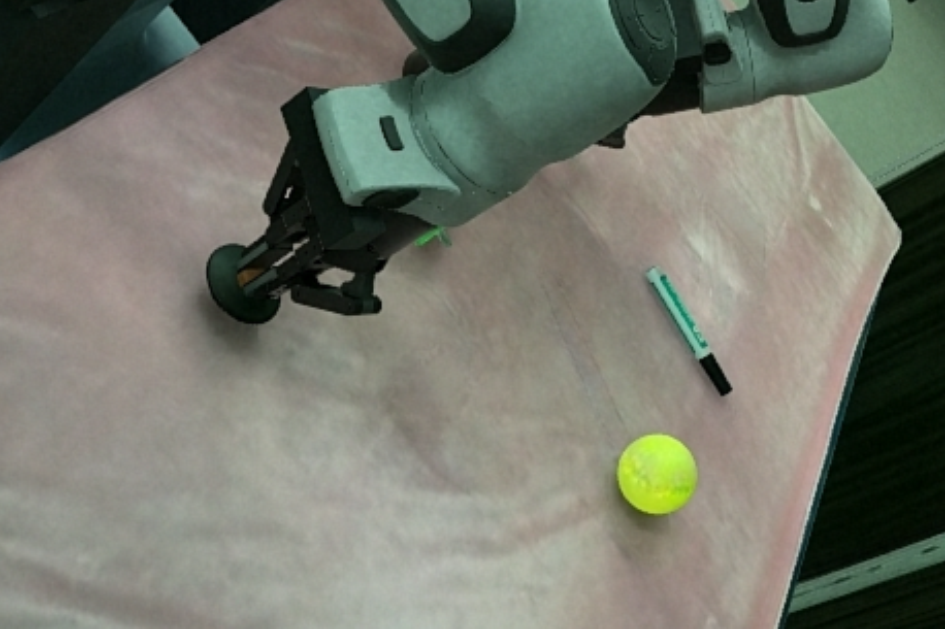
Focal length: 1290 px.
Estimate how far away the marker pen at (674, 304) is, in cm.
127.7
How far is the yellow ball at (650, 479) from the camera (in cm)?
109.2
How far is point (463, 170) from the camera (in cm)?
71.8
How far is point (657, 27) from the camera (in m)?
0.68
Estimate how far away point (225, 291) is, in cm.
86.1
